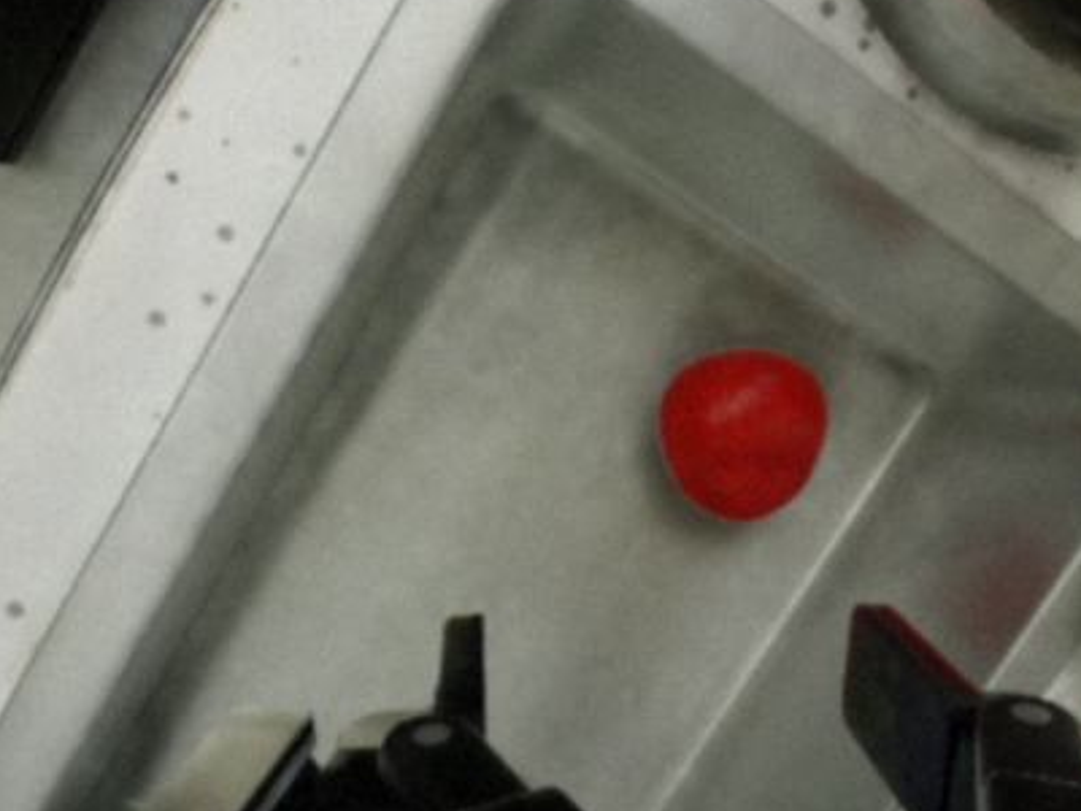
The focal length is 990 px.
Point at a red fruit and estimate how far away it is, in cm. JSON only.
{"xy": [714, 433], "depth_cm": 23.0}
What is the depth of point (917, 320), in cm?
23.8
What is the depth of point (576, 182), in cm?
24.0
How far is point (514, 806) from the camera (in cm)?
9.4
